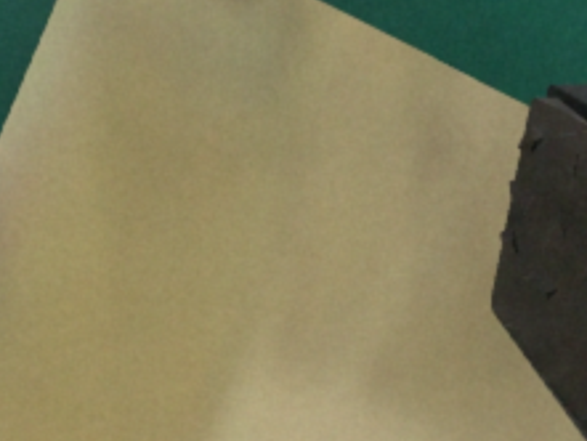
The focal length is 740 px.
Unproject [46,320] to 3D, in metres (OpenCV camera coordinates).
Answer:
(-0.040, 0.016, 0.115)

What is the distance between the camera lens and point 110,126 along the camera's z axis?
11.1 centimetres

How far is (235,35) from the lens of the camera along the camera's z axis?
11.2 centimetres

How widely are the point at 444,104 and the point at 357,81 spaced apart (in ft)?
0.046

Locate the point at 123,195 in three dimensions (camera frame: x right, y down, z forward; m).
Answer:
(-0.027, -0.004, 0.114)

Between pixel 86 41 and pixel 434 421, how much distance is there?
0.274ft

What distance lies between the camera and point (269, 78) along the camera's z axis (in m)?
0.114

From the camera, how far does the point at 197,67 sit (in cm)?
11.2

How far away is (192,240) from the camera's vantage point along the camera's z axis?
0.382 feet

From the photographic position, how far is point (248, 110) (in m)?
0.115

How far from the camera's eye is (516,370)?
0.424ft

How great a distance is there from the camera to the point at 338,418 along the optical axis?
126mm

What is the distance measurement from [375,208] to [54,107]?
5.2 centimetres

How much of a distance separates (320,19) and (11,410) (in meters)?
0.079

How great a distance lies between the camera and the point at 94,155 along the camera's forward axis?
0.112 metres

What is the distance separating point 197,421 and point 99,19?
0.066m

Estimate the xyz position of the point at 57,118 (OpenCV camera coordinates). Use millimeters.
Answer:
(-36, -16, 110)

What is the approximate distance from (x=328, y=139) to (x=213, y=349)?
3.8cm
